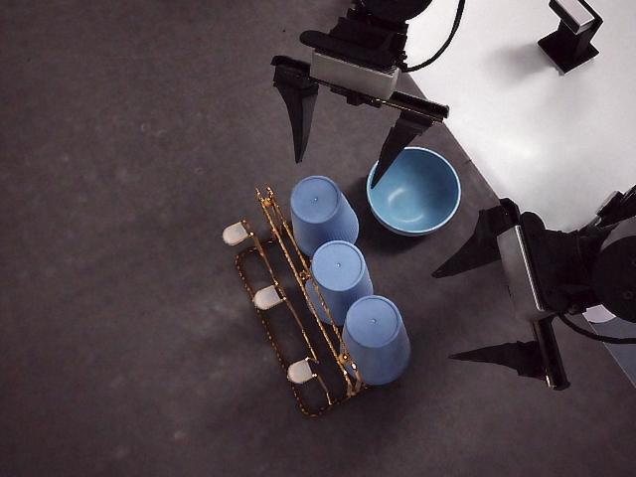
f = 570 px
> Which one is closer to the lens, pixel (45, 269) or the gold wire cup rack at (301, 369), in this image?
the gold wire cup rack at (301, 369)
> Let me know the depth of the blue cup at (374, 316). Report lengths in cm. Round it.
58 centimetres
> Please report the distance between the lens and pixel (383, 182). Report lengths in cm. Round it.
77 centimetres
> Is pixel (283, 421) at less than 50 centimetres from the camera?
nope
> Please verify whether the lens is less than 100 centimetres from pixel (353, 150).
yep
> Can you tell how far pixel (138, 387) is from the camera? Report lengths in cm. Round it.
71 centimetres
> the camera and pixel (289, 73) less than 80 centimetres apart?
yep
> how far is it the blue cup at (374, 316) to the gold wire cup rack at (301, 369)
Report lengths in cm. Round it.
9 centimetres
